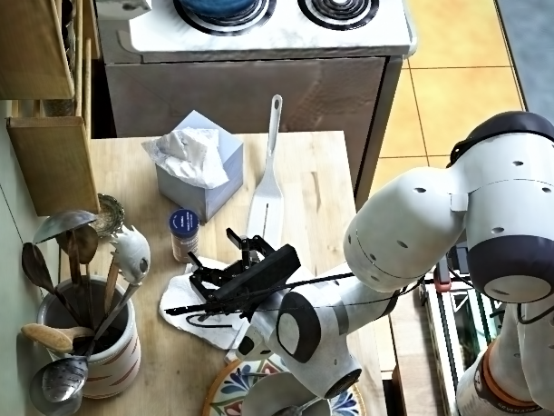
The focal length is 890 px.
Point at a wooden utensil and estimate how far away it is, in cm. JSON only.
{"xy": [63, 342], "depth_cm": 117.6}
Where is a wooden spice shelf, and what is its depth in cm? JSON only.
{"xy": [49, 152], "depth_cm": 123.5}
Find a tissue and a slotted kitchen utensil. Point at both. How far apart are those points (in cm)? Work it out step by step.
Tissue: at (188, 161), depth ≈ 151.8 cm
Slotted kitchen utensil: at (271, 195), depth ≈ 166.1 cm
Offset in the image plane ≈ 14.2 cm
Depth offset = 166.1 - 151.8 = 14.3 cm
Straight-line distance = √(offset in the image plane² + depth offset²) = √(14.2² + 14.3²) = 20.2 cm
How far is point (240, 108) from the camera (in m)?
1.99
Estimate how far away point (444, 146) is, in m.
2.91
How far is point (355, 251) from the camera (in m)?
1.04
